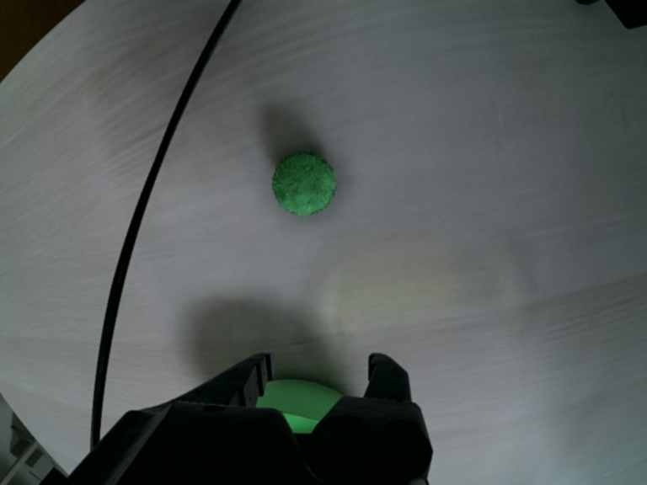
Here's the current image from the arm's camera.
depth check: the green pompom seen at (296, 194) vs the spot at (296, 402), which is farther The spot at (296, 402).
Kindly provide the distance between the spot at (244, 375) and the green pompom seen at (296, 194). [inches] 2.8 in.
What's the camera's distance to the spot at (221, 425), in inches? 2.0 in.
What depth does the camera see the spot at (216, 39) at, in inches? 3.5 in.
